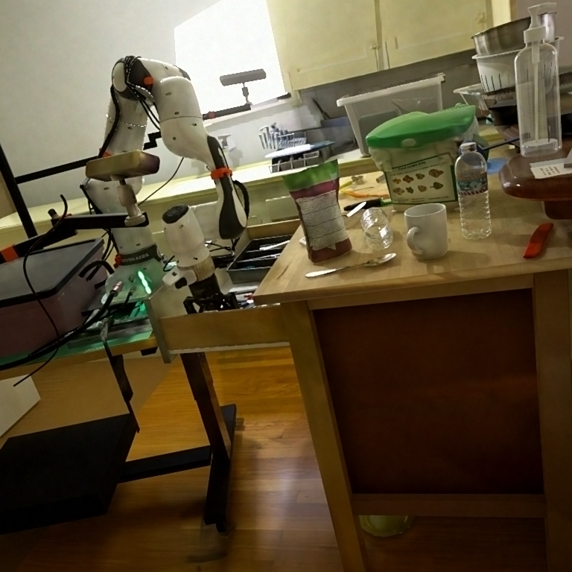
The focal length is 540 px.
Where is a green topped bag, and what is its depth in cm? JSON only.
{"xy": [332, 234], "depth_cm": 121.6}
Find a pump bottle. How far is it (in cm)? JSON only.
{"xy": [532, 118], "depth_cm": 103.2}
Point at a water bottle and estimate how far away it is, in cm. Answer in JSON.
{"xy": [477, 202], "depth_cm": 111.4}
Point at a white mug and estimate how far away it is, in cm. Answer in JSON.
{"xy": [425, 226], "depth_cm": 106.6}
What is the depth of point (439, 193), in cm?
136.3
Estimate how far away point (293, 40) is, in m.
2.454
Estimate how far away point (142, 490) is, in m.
2.033
